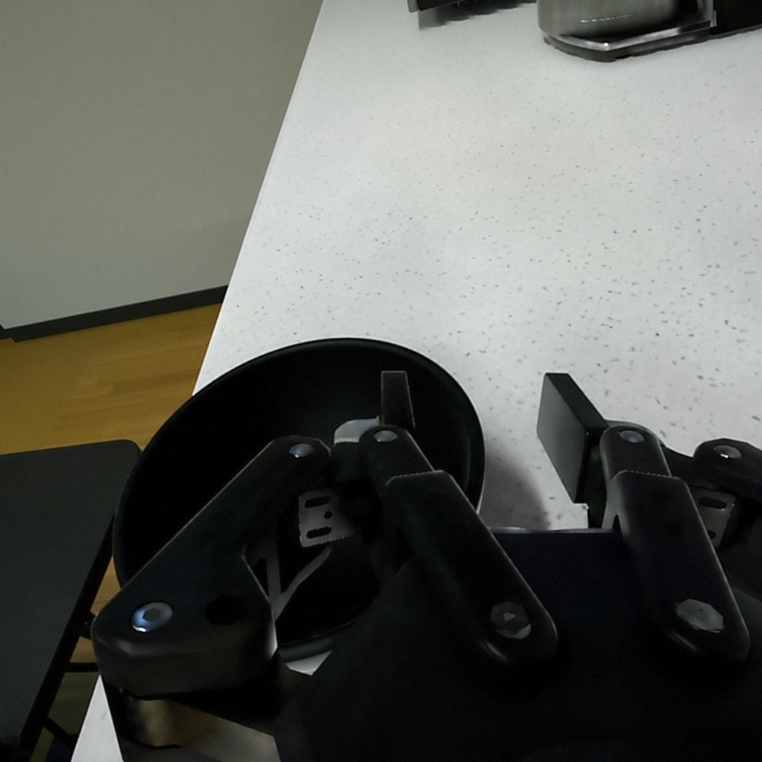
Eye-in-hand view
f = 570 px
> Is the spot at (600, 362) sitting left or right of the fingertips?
right
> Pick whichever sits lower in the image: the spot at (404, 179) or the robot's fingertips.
the robot's fingertips
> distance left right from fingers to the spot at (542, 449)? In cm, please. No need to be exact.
4 to the right
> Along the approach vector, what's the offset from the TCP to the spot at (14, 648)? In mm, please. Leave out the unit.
79
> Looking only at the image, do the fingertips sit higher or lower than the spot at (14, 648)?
higher
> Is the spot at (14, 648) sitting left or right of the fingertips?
left
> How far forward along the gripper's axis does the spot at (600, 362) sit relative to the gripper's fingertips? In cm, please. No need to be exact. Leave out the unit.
9
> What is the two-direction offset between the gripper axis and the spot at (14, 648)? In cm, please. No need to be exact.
23 to the left, 19 down
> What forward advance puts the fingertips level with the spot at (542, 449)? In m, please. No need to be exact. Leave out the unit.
0.05
